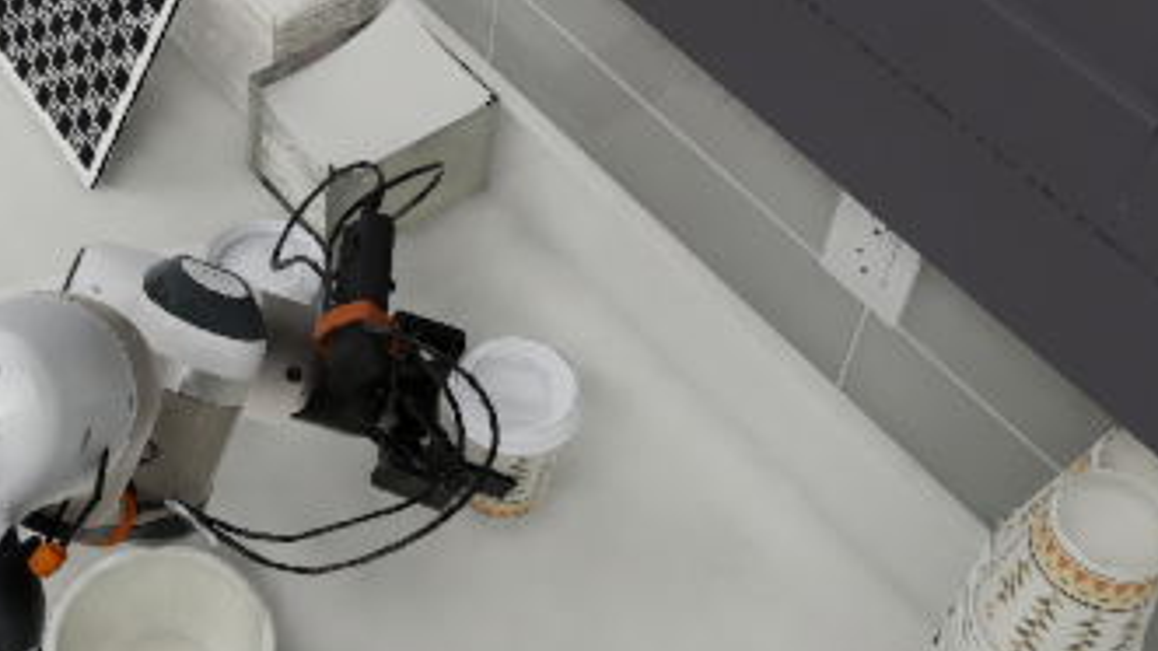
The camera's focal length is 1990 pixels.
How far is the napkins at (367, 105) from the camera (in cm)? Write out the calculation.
Real size: about 14.6 cm
Edge pixels: (307, 150), (443, 50)
Size in pixels = sqrt((443 - 307)^2 + (150 - 50)^2) = 169 px
Depth = focal length * real size / size in pixels = 1990 * 14.6 / 169 = 171.9 cm
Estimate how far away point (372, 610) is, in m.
1.423
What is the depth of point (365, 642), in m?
1.405
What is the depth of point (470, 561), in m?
1.454
